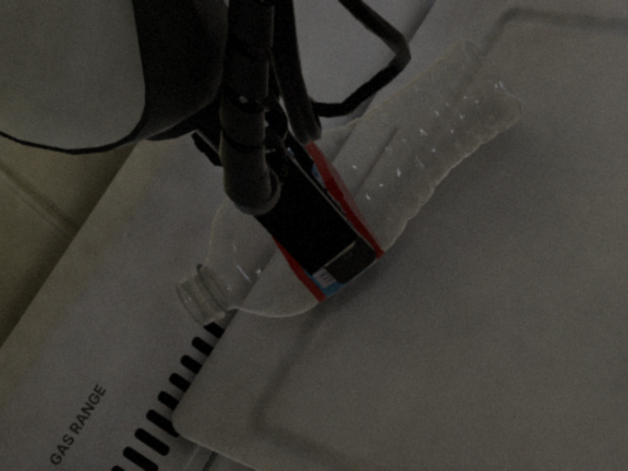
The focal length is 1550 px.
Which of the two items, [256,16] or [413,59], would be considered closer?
[256,16]

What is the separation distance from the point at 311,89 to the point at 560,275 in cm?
20.4

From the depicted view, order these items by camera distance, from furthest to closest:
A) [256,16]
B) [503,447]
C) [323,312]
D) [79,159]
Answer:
[79,159] → [323,312] → [503,447] → [256,16]

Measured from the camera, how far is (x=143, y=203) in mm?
787

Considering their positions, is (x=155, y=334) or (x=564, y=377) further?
(x=155, y=334)

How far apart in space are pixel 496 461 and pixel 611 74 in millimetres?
207

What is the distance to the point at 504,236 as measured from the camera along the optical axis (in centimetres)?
72.1

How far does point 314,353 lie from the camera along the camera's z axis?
2.446 feet

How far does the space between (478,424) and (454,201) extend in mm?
131

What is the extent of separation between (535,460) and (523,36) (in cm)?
25.0

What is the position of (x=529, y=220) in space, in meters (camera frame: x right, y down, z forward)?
(0.100, -0.007, 0.718)

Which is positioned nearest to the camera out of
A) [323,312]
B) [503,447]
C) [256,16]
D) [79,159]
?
[256,16]

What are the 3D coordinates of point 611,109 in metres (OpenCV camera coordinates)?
(0.140, -0.060, 0.730)

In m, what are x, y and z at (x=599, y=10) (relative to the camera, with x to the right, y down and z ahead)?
(0.143, -0.113, 0.774)

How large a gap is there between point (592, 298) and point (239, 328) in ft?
0.646

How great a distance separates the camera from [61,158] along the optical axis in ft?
2.662

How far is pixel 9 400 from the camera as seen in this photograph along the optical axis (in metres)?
0.753

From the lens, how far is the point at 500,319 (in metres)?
0.693

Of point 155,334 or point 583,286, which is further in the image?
point 155,334

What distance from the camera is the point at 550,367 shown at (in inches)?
26.06

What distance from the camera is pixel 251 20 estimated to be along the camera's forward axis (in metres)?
0.413

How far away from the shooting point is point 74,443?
76.3 centimetres

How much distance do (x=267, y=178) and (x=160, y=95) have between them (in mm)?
55
